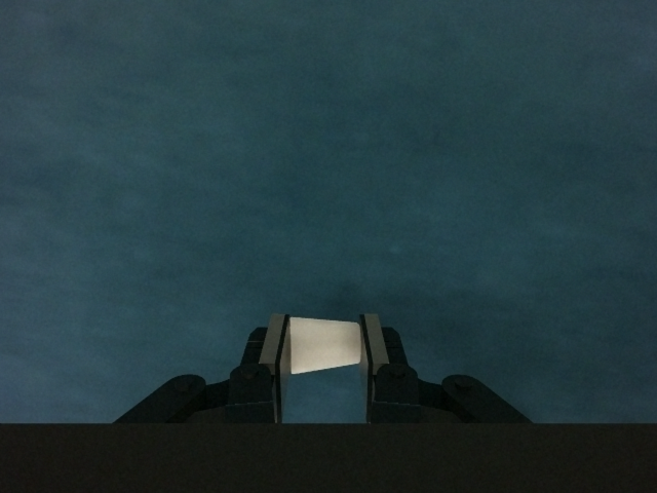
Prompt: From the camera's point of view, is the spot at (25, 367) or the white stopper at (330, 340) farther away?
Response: The spot at (25, 367).

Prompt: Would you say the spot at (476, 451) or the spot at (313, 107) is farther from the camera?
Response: Farther: the spot at (313, 107)

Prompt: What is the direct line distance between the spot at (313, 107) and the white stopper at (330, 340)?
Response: I'd say 89 mm.

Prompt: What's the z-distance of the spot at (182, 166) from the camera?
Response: It's about 203 mm away.

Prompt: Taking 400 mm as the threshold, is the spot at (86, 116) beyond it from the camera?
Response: no

